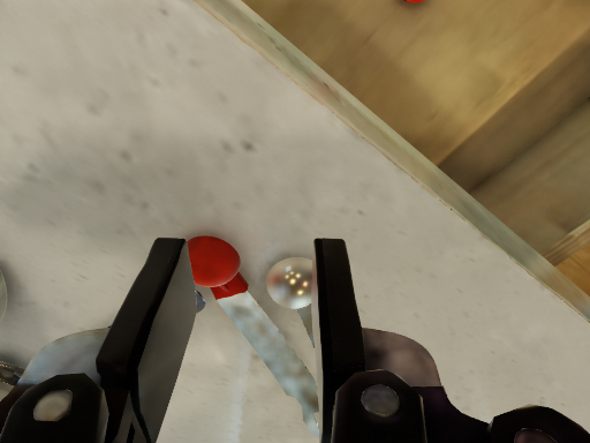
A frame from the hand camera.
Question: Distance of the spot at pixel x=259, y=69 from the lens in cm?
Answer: 12.8

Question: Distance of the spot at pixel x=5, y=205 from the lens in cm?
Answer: 15.8

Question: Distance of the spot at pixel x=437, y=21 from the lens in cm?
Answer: 26.1

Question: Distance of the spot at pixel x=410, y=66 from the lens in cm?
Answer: 27.6

